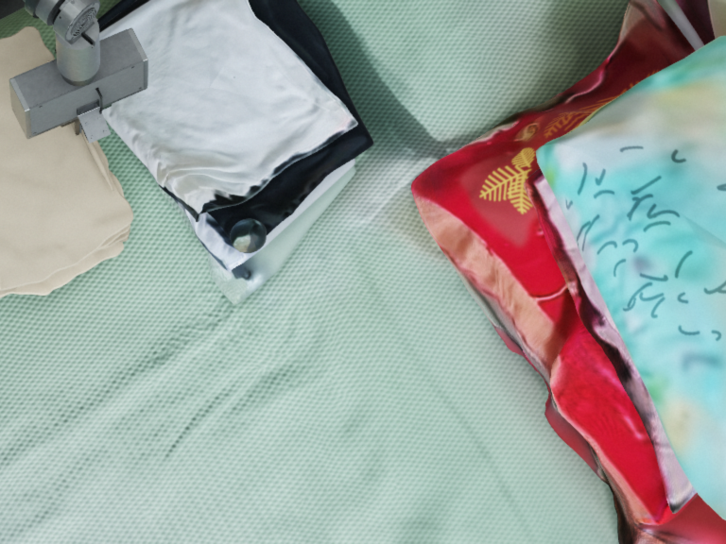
<question>depth from camera for pixel (706, 503)
[m]</question>
<answer>3.85 m</answer>
<question>the depth at pixel (253, 24)? [m]</question>
<answer>3.95 m</answer>
<question>depth from camera for pixel (326, 185)
[m]</question>
<answer>3.93 m</answer>
